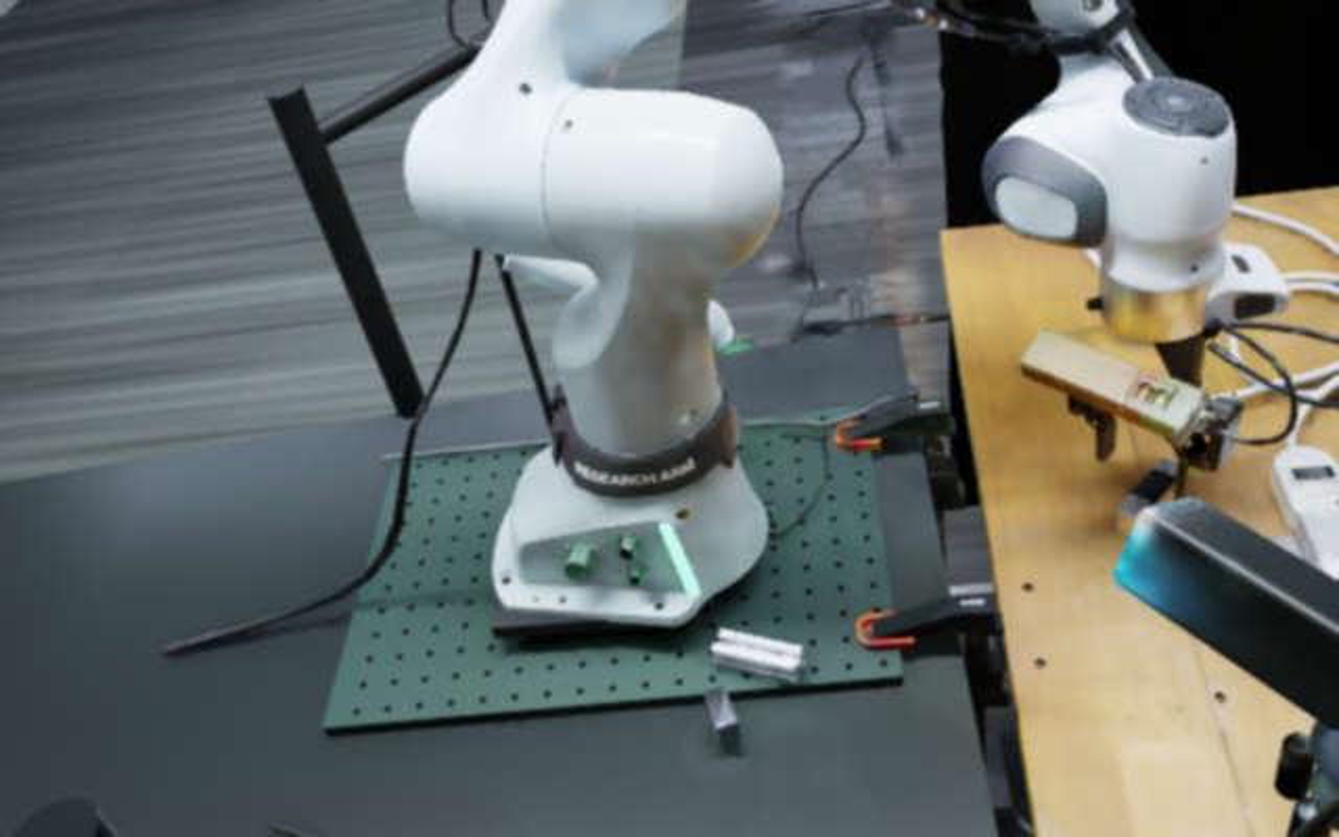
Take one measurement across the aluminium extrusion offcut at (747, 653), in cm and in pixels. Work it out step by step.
Physical size ≈ 6.7 cm
Opposite edges: (713, 646), (803, 666)
Apparent size = √((803 - 713)² + (666 - 646)²) = 92 px
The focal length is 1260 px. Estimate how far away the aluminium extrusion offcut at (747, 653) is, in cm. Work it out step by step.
Depth = focal length · physical size / apparent size = 1260 · 6.7 / 92 = 91.8 cm
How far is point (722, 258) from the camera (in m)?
0.755
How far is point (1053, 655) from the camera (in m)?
1.007
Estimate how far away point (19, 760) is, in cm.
101.9
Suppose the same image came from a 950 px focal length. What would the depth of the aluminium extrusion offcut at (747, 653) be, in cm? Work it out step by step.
Depth = focal length · physical size / apparent size = 950 · 6.7 / 92 = 69.2 cm
